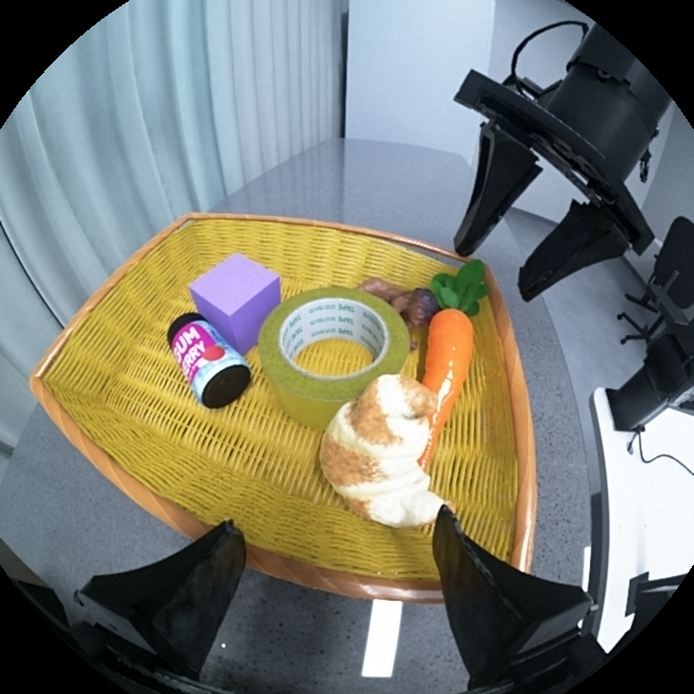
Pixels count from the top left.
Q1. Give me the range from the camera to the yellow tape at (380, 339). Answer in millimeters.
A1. 217 mm

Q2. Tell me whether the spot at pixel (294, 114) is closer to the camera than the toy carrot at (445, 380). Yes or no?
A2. No

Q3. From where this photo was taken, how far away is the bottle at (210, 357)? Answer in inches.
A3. 7.1 in

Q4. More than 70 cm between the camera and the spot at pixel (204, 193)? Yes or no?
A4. No

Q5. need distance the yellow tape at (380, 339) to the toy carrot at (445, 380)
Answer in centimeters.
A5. 5.9 cm

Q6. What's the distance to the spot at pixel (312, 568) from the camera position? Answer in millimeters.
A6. 100 mm

